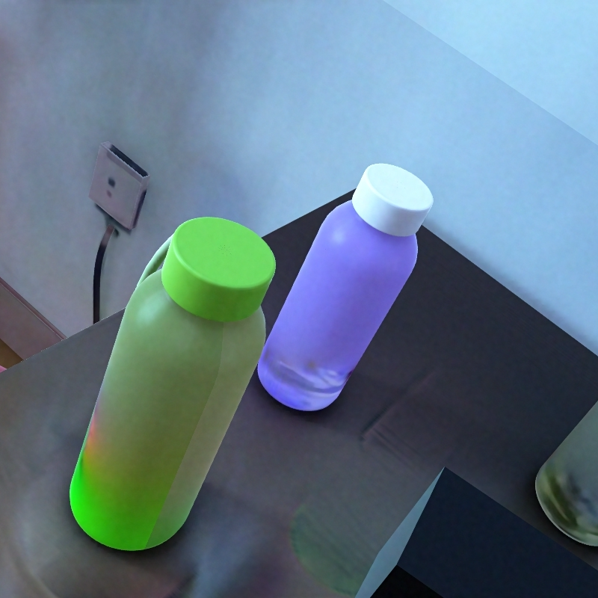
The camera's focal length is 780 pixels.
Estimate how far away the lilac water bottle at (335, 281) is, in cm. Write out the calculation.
Actual size ≈ 6.6 cm
Opposite edges: (303, 262), (387, 312)
Size in pixels = √((387 − 303)² + (312 − 262)²) = 98 px
Depth = focal length × actual size / size in pixels = 780 × 6.6 / 98 = 52.5 cm
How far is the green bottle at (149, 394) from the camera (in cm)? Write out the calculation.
Actual size ≈ 6.7 cm
Opposite edges: (104, 374), (227, 430)
Size in pixels = √((227 − 104)² + (430 − 374)²) = 135 px
Depth = focal length × actual size / size in pixels = 780 × 6.7 / 135 = 38.7 cm
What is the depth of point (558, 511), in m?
0.59
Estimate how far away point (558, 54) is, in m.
0.74
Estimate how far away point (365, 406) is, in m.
0.61
